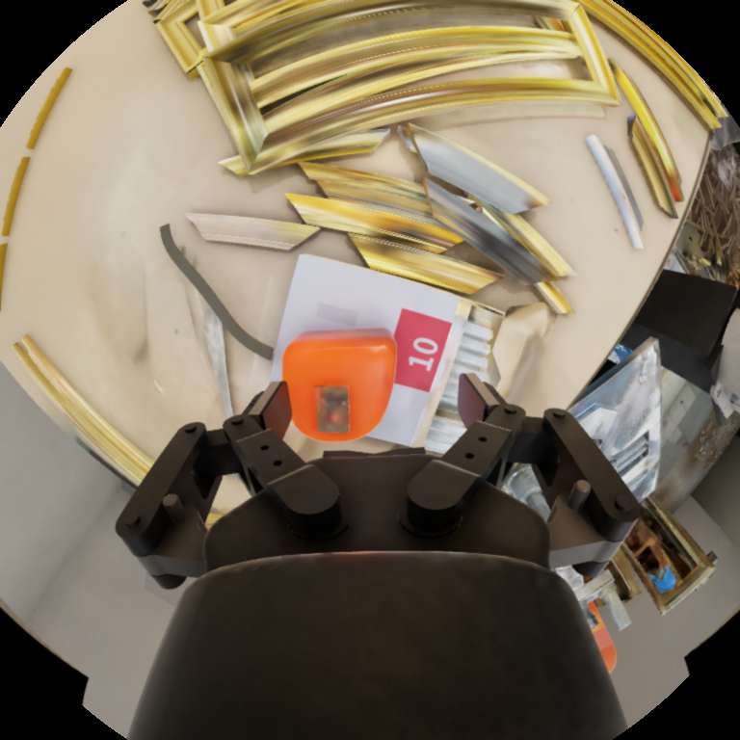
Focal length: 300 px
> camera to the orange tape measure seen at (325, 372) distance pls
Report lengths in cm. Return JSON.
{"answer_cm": 17.5}
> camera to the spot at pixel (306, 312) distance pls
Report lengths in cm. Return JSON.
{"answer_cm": 19.9}
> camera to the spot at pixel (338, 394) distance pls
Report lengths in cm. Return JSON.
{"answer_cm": 17.7}
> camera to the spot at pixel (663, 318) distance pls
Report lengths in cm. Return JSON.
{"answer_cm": 34.8}
